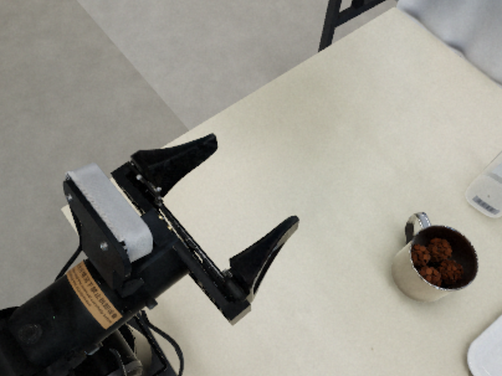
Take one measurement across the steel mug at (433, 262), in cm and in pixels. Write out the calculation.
Actual size ≈ 10.7 cm
Edge pixels: (414, 300), (452, 228)
Size in pixels = √((452 − 414)² + (300 − 228)²) = 81 px
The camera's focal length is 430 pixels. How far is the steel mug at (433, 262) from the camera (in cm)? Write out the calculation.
Depth = focal length × actual size ÷ size in pixels = 430 × 10.7 ÷ 81 = 56.8 cm
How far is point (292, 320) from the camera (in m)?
0.563
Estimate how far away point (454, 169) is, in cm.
66.0
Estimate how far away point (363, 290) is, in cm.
58.0
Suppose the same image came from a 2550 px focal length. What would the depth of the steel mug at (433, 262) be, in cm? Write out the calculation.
Depth = focal length × actual size ÷ size in pixels = 2550 × 10.7 ÷ 81 = 336.9 cm
